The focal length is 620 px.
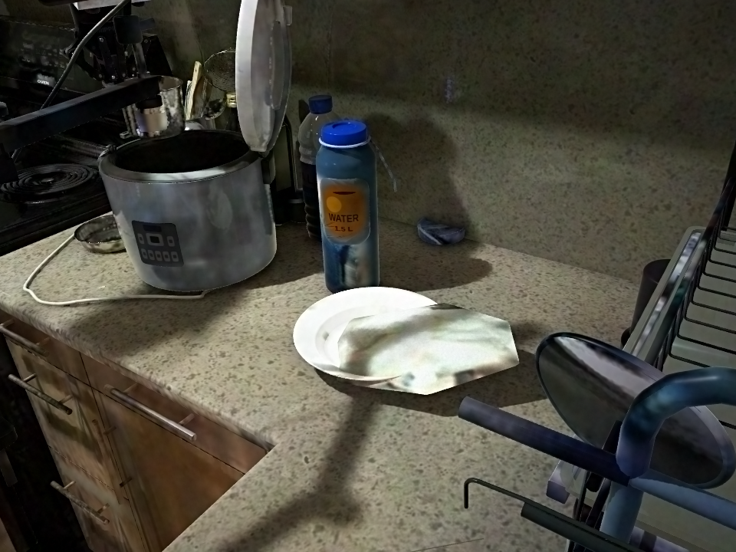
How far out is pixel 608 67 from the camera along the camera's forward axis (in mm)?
930

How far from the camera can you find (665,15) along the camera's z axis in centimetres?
85.9

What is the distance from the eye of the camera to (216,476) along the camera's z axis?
982 mm

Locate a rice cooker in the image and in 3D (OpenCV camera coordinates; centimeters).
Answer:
[159, 218], at (-32.5, -9.1, 98.3)

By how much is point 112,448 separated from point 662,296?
3.422 feet

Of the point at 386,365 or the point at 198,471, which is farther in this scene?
the point at 198,471

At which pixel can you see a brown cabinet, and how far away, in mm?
(152, 464), 1107 mm

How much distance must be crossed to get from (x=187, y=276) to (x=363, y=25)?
21.77 inches

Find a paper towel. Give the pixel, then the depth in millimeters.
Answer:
(460, 337), 836 millimeters

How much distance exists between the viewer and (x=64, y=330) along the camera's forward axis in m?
0.99

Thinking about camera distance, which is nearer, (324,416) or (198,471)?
(324,416)

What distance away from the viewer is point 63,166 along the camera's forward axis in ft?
4.92

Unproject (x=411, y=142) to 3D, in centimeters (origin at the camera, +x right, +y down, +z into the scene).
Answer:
(8.3, -25.5, 119.1)

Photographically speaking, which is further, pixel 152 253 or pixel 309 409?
pixel 152 253

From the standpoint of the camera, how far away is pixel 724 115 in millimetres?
869

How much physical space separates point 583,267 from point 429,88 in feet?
1.39

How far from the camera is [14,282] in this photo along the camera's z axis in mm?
1122

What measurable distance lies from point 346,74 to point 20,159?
3.063ft

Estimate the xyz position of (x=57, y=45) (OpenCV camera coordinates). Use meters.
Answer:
(-0.749, -0.556, 1.521)

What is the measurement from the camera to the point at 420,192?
4.032 ft
